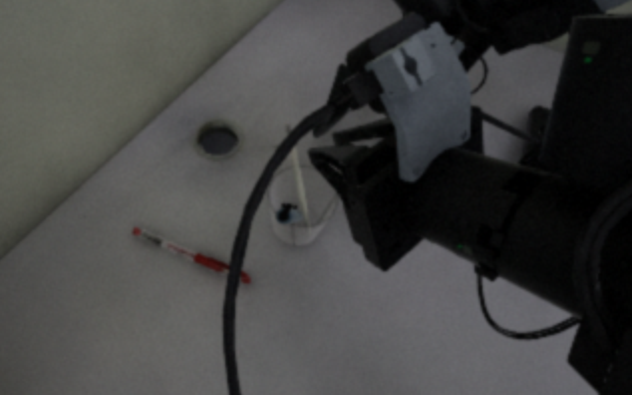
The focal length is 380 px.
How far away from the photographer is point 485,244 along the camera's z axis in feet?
0.68

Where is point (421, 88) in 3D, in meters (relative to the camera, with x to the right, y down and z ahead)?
(0.052, -0.057, 0.206)

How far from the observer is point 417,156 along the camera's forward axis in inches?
8.47

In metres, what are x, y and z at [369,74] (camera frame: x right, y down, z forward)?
(0.026, -0.066, 0.204)

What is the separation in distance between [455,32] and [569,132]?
283mm

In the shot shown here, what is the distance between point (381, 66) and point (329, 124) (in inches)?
10.73

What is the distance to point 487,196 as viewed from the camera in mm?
202

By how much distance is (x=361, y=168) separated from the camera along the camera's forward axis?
0.772 ft

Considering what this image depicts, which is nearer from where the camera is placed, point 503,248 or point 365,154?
point 503,248

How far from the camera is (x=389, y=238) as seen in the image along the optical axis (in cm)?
24.3

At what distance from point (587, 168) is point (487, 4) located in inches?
11.25

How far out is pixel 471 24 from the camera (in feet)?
1.23

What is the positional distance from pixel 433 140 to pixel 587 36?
0.08 meters

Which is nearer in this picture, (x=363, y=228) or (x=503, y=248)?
(x=503, y=248)

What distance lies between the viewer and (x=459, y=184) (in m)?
0.21

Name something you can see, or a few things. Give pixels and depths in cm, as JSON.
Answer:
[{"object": "clear red pen", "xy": [172, 246], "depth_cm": 41.0}]

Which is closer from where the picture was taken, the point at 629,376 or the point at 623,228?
the point at 629,376

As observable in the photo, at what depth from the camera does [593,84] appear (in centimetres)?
15.4
